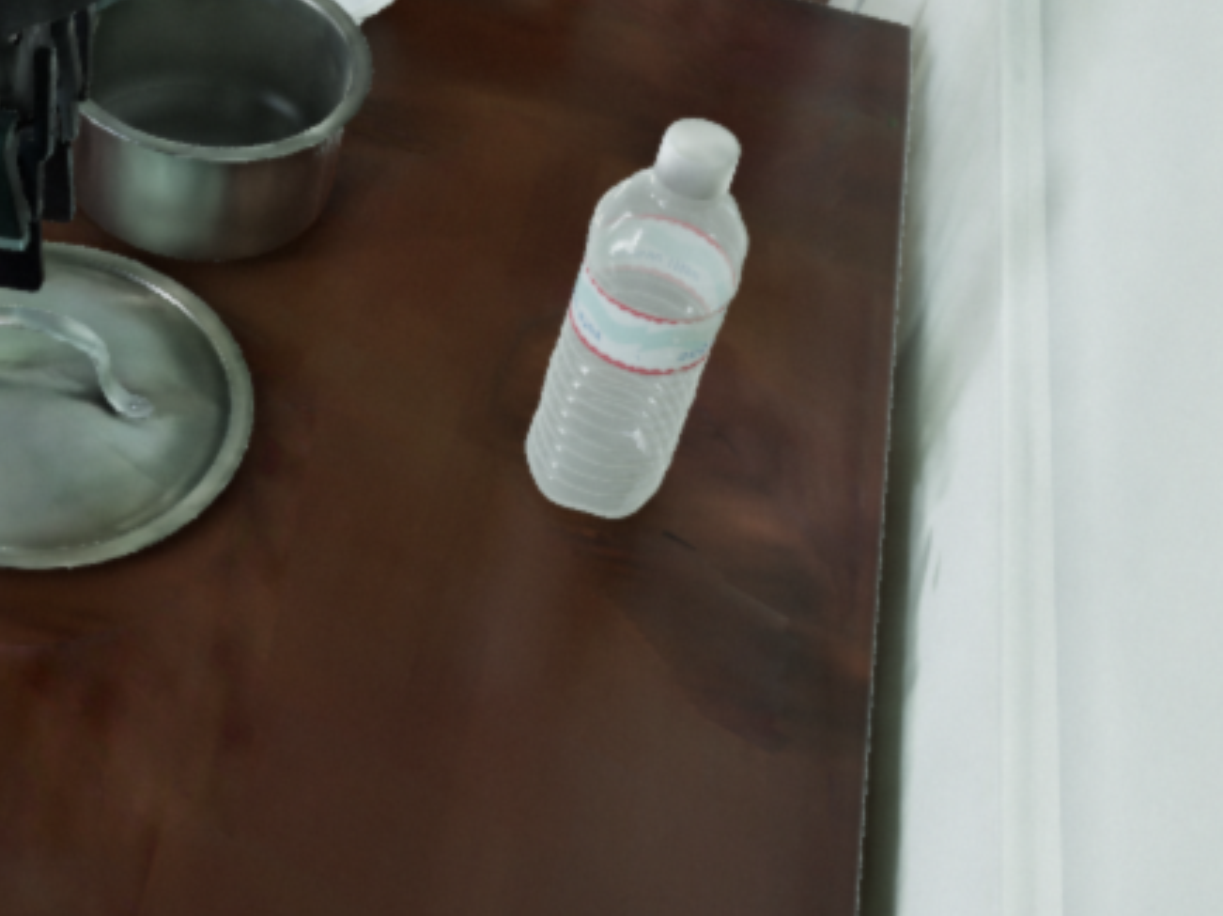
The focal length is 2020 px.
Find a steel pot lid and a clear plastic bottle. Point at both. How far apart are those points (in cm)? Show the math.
Steel pot lid: pixel (40, 426), depth ≈ 87.7 cm
Clear plastic bottle: pixel (601, 412), depth ≈ 84.7 cm
Offset across the image ≈ 24.0 cm
Depth offset = 87.7 − 84.7 = 3.0 cm
Distance = √(offset across the image² + depth offset²) = √(24.0² + 3.0²) = 24.2 cm
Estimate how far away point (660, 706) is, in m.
0.84
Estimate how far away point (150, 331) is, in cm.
93.0
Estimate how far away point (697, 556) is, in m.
0.89
